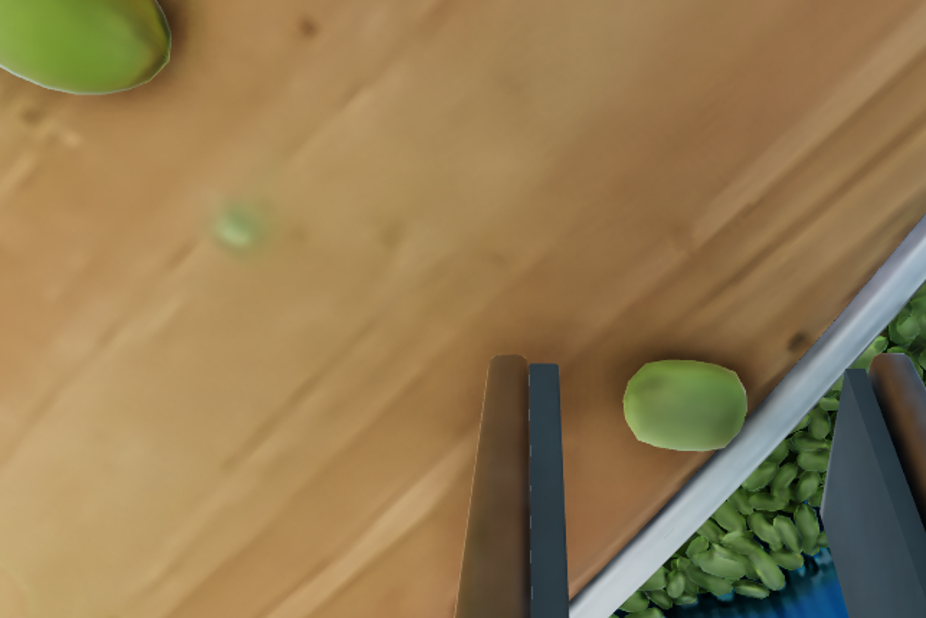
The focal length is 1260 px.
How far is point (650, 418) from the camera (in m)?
0.138
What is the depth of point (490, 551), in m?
0.105
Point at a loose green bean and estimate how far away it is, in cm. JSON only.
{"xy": [691, 399], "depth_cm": 13.7}
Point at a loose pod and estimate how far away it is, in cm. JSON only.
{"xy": [41, 2], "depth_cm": 11.5}
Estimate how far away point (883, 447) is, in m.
0.118
